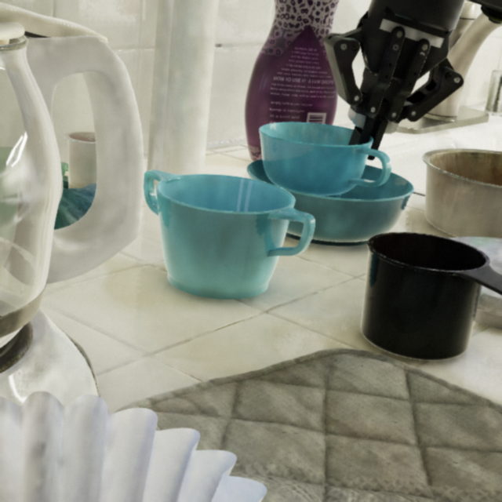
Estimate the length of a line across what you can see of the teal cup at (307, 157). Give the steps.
Actual span ≈ 11.2 cm
Edge pixels: (262, 152), (391, 168)
Span in pixels = √((391 - 262)² + (168 - 152)²) = 130 px
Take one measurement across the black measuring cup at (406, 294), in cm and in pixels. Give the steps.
Actual span ≈ 7.1 cm
Edge pixels: (364, 291), (479, 301)
Span in pixels = √((479 - 364)² + (301 - 291)²) = 115 px
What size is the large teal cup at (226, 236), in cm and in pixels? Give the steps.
Actual span ≈ 10.4 cm
Edge pixels: (160, 232), (309, 243)
Span in pixels = √((309 - 160)² + (243 - 232)²) = 149 px
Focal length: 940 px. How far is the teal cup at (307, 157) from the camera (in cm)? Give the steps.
Depth = focal length · actual span / span in pixels = 940 · 11.2 / 130 = 81.0 cm
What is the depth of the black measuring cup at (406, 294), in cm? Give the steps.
Depth = focal length · actual span / span in pixels = 940 · 7.1 / 115 = 58.0 cm
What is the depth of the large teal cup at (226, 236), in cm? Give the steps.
Depth = focal length · actual span / span in pixels = 940 · 10.4 / 149 = 65.6 cm
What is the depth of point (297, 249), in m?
0.63
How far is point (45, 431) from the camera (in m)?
0.35
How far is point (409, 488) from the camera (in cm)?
42.6
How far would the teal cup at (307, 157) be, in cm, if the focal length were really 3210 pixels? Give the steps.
Depth = focal length · actual span / span in pixels = 3210 · 11.2 / 130 = 276.6 cm
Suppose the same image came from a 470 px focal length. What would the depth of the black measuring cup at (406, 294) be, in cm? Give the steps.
Depth = focal length · actual span / span in pixels = 470 · 7.1 / 115 = 29.0 cm
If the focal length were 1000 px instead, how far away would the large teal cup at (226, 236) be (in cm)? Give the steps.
Depth = focal length · actual span / span in pixels = 1000 · 10.4 / 149 = 69.8 cm
